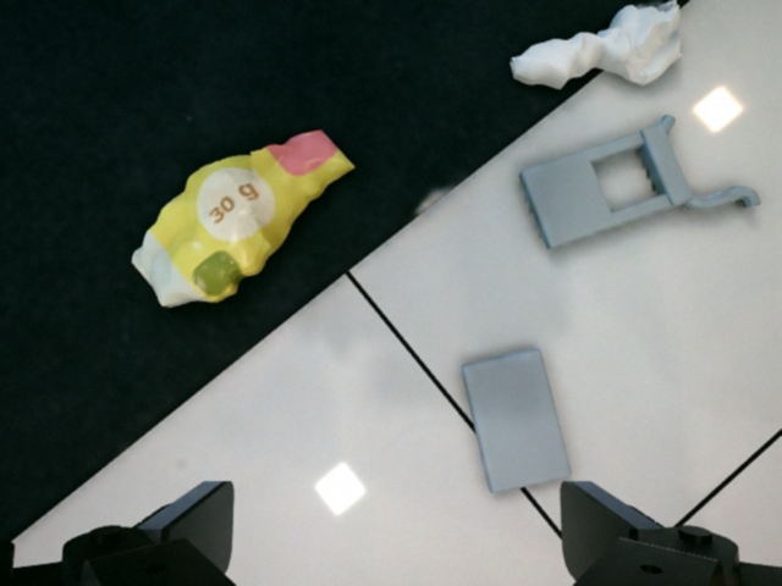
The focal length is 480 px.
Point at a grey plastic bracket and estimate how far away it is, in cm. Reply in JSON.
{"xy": [571, 193], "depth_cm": 28.2}
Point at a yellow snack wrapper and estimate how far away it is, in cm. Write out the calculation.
Pixel: (260, 199)
Edge pixels: (157, 297), (309, 132)
Span in the image = √((309 − 157)² + (297 − 132)²) = 224 px
Real span ≈ 13.0 cm
Depth = focal length × real span ÷ span in the image = 480 × 13.0 ÷ 224 = 27.9 cm
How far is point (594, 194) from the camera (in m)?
0.282
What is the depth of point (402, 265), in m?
0.288
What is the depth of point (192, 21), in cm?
30.3
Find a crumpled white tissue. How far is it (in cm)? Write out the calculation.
Pixel: (620, 51)
Edge pixels: (510, 59), (680, 40)
Span in the image = √((680 − 510)² + (59 − 40)²) = 171 px
Real span ≈ 10.0 cm
Depth = focal length × real span ÷ span in the image = 480 × 10.0 ÷ 171 = 28.1 cm
